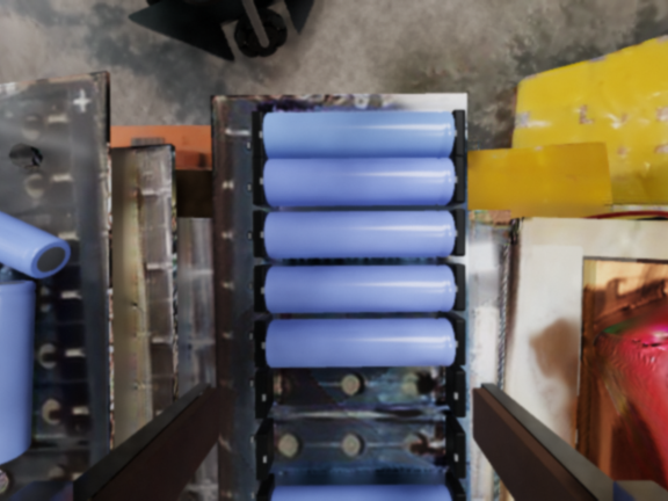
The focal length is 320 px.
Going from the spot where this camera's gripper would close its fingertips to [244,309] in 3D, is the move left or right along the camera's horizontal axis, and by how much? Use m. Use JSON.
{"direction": "left", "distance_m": 0.040}

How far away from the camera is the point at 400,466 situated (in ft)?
0.426

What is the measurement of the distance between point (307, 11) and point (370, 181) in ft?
2.819

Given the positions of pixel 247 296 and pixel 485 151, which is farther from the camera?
pixel 485 151

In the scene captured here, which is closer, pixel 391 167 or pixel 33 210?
pixel 391 167

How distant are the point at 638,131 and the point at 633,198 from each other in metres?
0.123

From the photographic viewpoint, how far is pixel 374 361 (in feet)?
0.370

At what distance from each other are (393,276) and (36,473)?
0.177 metres

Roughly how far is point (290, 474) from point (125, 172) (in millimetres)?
158

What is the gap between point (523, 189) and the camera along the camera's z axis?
1.459 feet

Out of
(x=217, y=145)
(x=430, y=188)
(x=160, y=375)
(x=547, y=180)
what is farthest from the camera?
(x=547, y=180)

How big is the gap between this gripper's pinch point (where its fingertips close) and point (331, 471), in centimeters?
5.8

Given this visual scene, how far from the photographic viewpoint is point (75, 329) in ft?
0.470

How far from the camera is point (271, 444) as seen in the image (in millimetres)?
128

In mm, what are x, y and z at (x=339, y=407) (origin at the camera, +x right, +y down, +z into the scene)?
(3, 65, 131)

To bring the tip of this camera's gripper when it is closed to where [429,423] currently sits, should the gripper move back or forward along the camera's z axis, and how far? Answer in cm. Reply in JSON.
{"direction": "forward", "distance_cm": 3.6}

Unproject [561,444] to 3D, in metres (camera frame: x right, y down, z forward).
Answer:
(0.046, 0.039, 0.062)

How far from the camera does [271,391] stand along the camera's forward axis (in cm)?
12.8

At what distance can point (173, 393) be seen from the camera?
0.532 ft

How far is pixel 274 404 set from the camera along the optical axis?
132 mm

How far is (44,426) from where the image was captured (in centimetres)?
14.4

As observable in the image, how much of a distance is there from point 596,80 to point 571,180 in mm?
280

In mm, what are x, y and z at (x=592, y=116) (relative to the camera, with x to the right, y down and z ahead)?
(474, -245, 558)

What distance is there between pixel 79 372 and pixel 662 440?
0.782 feet

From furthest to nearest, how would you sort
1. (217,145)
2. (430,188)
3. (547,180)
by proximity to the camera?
(547,180)
(217,145)
(430,188)

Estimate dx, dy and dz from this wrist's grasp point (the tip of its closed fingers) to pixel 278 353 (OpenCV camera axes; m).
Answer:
(-0.023, -0.011, 0.020)

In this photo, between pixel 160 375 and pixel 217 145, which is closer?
pixel 217 145
